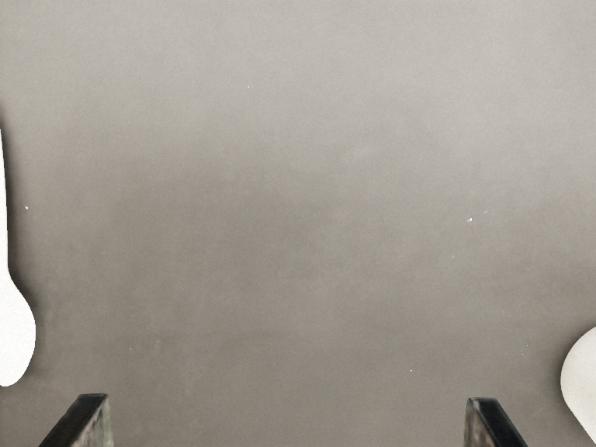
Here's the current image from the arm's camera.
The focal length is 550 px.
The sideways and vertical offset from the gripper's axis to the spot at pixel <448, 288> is 8.3 cm right and 1.9 cm down.
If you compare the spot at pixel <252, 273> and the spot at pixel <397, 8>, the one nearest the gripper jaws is the spot at pixel <252, 273>.
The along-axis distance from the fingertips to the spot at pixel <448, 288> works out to 14.6 cm.
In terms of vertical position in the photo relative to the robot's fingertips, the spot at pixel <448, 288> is further up.
